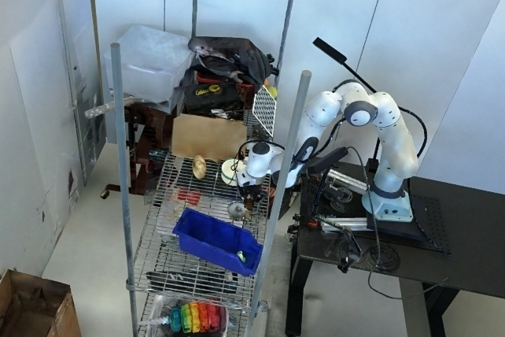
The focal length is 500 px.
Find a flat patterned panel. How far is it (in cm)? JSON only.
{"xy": [260, 101], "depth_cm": 272.3}
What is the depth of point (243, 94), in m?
2.657
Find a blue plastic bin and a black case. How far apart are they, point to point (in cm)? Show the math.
Blue plastic bin: at (226, 245), depth ≈ 214.0 cm
Black case: at (194, 97), depth ≈ 250.4 cm
Offset in the image plane ≈ 64.6 cm
Depth offset = 250.4 − 214.0 = 36.4 cm
Straight-line distance = √(offset in the image plane² + depth offset²) = √(64.6² + 36.4²) = 74.1 cm
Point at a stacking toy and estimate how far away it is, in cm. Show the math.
Pixel: (189, 315)
Edge pixels: (182, 305), (182, 331)
Apparent span = 331 − 305 = 26 px
Physical span ≈ 11.5 cm
Depth = focal length × physical span ÷ apparent span = 500 × 11.5 ÷ 26 = 221.2 cm
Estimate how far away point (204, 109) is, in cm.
248.1
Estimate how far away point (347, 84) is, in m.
1.914
